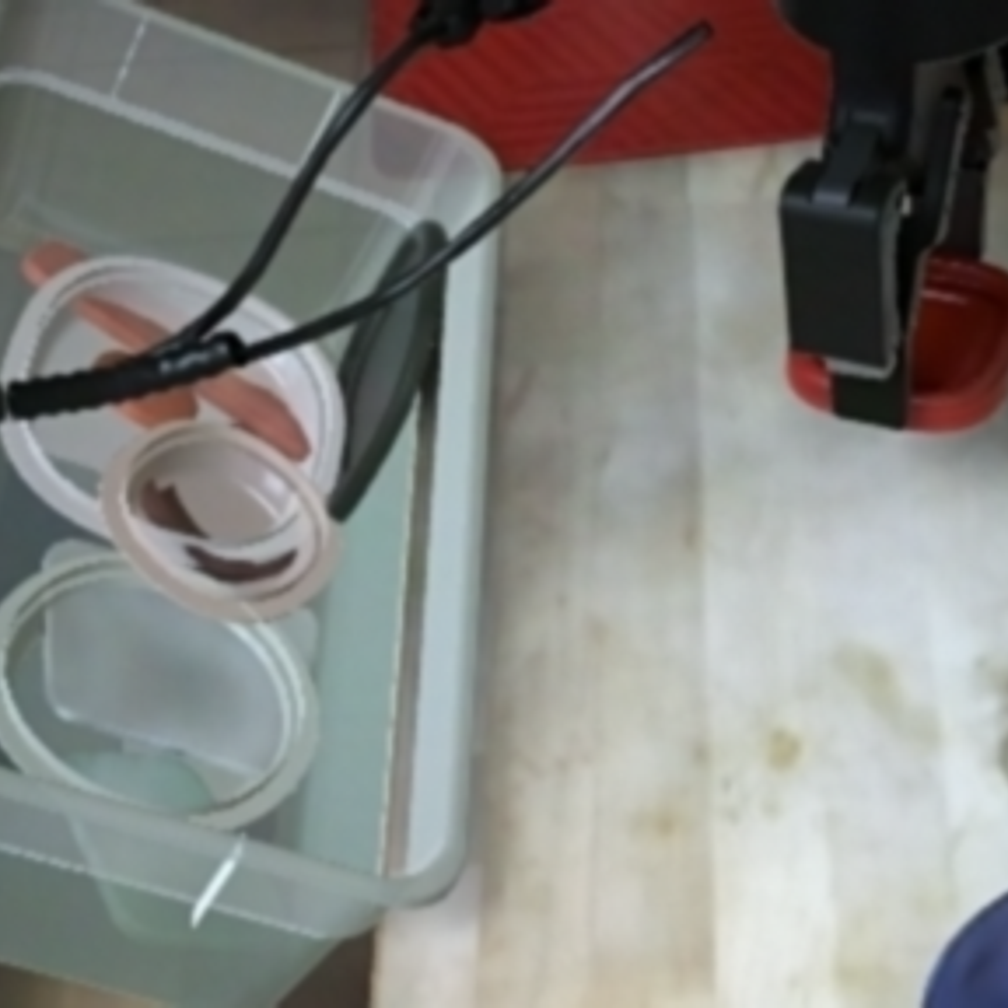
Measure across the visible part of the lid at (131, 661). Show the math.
Real size ≈ 8.1 cm
Edges: (46, 636), (282, 708)
Size in the image = √((282 − 46)² + (708 − 636)²) = 247 px
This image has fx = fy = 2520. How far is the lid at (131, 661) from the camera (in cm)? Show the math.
Distance = focal length × real size ÷ size in the image = 2520 × 8.1 ÷ 247 = 82.6 cm
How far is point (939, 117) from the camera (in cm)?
66.0
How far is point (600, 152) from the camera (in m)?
0.936
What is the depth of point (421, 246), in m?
0.875
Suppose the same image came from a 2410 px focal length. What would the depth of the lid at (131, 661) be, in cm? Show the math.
Distance = focal length × real size ÷ size in the image = 2410 × 8.1 ÷ 247 = 79.0 cm
